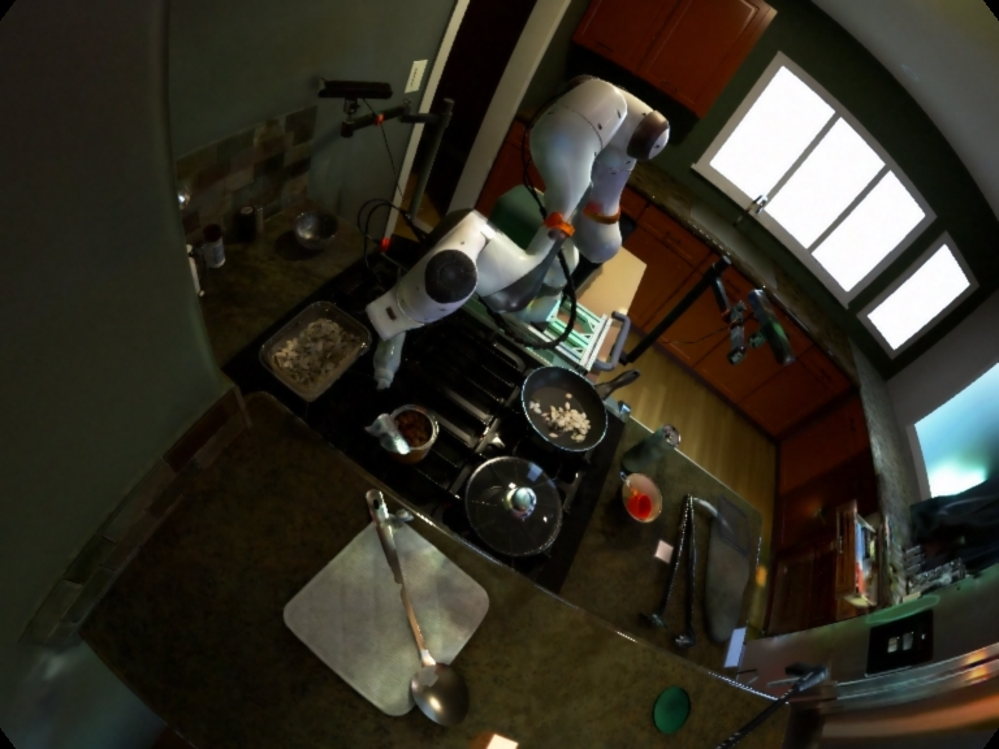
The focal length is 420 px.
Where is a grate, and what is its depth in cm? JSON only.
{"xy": [492, 342], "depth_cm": 97.4}
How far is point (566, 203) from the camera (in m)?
0.594
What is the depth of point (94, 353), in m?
0.216
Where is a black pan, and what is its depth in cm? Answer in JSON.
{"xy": [546, 379], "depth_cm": 91.7}
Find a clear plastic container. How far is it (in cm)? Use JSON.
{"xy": [346, 323], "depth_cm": 74.8}
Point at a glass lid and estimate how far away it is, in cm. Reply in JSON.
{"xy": [502, 507], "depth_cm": 70.3}
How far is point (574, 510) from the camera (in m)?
0.844
